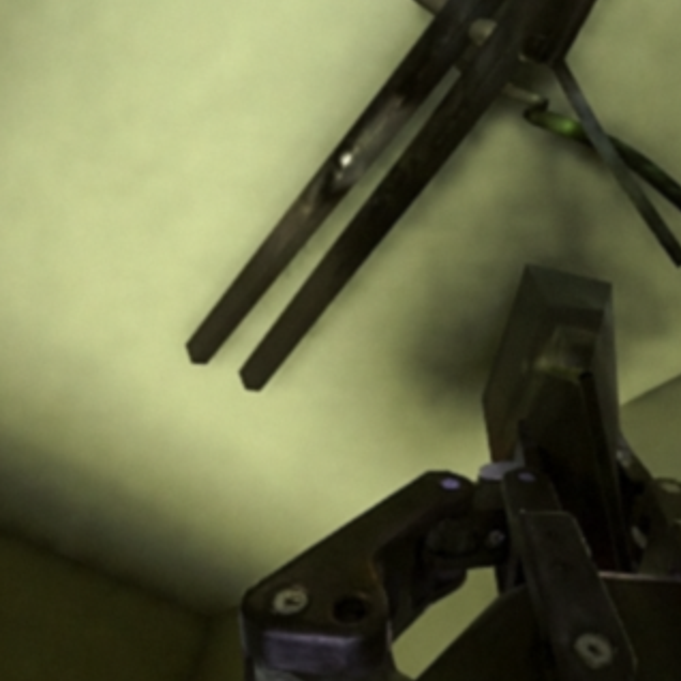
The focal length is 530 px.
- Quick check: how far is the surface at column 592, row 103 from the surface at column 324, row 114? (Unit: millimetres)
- Estimated: 100 millimeters.
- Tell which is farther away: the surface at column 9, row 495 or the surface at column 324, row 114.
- Looks like the surface at column 9, row 495.
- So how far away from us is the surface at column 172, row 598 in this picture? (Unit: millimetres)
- Close to 452 millimeters.
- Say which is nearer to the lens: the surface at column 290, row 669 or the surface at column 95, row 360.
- the surface at column 290, row 669
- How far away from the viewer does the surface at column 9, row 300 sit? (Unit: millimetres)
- It's about 300 millimeters away.
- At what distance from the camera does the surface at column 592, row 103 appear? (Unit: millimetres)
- 195 millimeters.
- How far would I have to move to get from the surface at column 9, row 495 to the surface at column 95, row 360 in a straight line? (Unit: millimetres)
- Somewhere around 149 millimeters.
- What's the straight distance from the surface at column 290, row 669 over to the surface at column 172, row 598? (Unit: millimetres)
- Roughly 426 millimeters.
